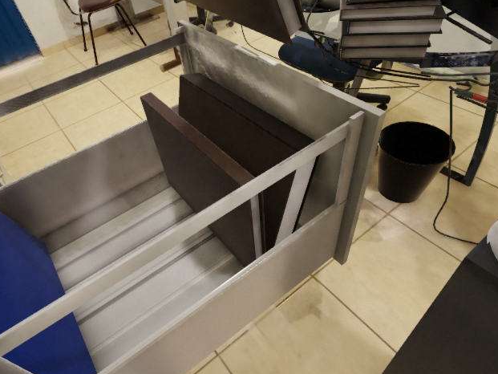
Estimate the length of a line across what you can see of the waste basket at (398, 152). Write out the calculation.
Actual size ~ 34.6 cm
Edge pixels: (411, 202), (415, 122)
Size in pixels = sqrt((415 - 411)**2 + (202 - 122)**2) = 80 px
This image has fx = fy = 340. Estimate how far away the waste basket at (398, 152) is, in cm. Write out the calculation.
Depth = focal length * actual size / size in pixels = 340 * 34.6 / 80 = 147.1 cm
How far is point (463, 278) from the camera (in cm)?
51.4
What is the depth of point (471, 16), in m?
0.970
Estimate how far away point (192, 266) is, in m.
0.585
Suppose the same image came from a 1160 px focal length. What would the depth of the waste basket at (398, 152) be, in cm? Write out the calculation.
Depth = focal length * actual size / size in pixels = 1160 * 34.6 / 80 = 501.7 cm
